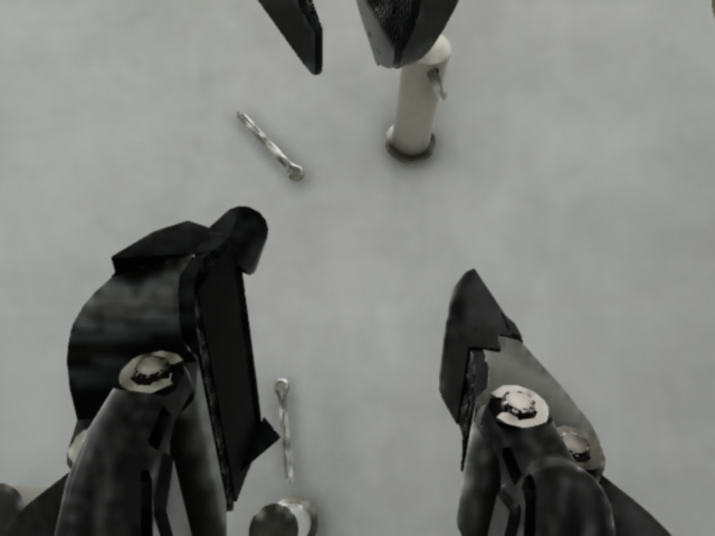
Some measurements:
Which object has the greater depth, pixel [379, 49] or the silver cotter pin seen at [285, 456]?

the silver cotter pin seen at [285, 456]

From the camera, how far is pixel [505, 106]?

289 millimeters

Can you tell if pixel [686, 16] is closer to the camera than pixel [56, 431]? Answer yes or no.

no

Estimate how far from the lens pixel [333, 53] is.

303 millimeters

Which is the far one, pixel [32, 496] or pixel [151, 472]?

pixel [32, 496]

what's the real distance the silver cotter pin seen at [285, 456] to pixel [32, 496]

88 millimeters

